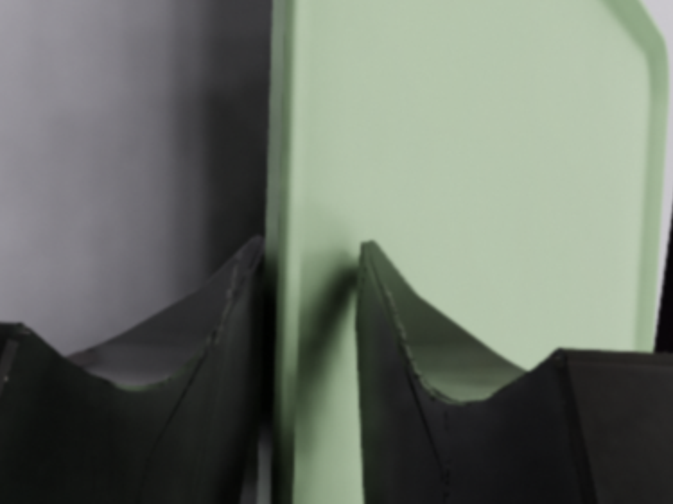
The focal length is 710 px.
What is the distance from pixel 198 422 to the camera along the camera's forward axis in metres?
0.08

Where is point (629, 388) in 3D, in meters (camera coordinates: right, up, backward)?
(0.014, -0.007, -0.034)

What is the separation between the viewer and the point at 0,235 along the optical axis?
0.14m

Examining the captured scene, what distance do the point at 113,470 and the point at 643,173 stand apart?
1.415 ft

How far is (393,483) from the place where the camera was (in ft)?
0.30

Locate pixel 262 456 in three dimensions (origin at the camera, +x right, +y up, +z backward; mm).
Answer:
(-14, -38, -131)

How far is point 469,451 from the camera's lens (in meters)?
0.05

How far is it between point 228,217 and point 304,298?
54mm

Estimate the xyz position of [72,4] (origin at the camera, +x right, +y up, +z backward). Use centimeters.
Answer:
(-5.5, 5.1, -15.2)

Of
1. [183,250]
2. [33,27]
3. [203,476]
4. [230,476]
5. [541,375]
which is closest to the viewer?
[541,375]

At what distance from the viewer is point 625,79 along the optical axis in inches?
14.67

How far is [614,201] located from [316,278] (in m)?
0.27

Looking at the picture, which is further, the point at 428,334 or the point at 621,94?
the point at 621,94

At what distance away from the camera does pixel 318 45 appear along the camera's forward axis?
5.54 inches

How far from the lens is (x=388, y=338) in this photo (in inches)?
3.82

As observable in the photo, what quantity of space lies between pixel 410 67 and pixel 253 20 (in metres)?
0.05

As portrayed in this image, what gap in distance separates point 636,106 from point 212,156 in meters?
0.30

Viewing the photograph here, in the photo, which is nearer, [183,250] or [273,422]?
[273,422]

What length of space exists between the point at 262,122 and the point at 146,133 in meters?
0.04

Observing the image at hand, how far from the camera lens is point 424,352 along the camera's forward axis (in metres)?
0.09

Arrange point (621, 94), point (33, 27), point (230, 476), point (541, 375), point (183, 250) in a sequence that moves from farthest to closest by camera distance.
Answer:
point (621, 94) > point (183, 250) > point (33, 27) > point (230, 476) > point (541, 375)

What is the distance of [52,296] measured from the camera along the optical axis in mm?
151
